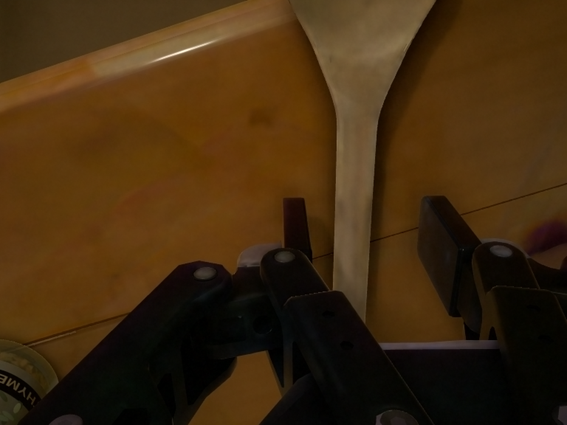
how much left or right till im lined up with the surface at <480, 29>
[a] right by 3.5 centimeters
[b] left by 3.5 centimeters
a
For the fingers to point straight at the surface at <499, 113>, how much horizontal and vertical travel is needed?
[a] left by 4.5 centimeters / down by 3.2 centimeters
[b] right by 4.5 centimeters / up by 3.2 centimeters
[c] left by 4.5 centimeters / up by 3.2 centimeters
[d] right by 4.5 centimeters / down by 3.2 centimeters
b
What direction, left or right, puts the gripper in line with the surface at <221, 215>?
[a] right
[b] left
b
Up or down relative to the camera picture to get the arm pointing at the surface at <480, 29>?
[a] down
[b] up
b
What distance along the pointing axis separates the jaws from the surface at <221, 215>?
1.0 centimeters
